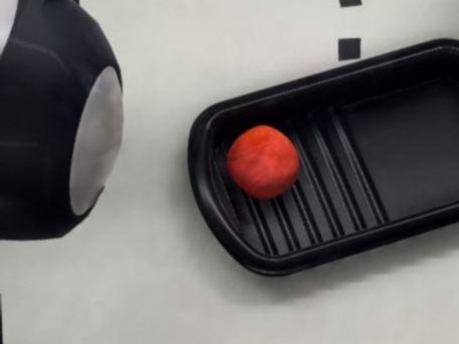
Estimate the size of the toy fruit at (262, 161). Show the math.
Actual size ≈ 5.4 cm
Edges: (238, 137), (289, 189)
Size in pixels = sqrt((289 - 238)^2 + (189 - 137)^2) = 73 px
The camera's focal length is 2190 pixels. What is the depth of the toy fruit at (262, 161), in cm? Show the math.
Distance from the camera = focal length * actual size / size in pixels = 2190 * 5.4 / 73 = 162.0 cm
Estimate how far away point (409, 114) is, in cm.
168.2
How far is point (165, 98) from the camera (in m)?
1.685
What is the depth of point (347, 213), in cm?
163.7
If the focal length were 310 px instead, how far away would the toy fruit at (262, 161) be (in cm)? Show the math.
Distance from the camera = focal length * actual size / size in pixels = 310 * 5.4 / 73 = 22.9 cm
